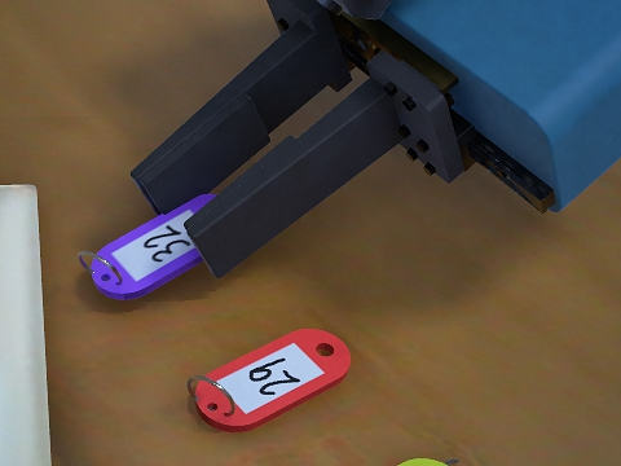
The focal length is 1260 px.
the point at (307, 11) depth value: 37.5 cm
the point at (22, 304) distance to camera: 34.3 cm
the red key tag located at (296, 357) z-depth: 35.7 cm
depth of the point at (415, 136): 37.0 cm
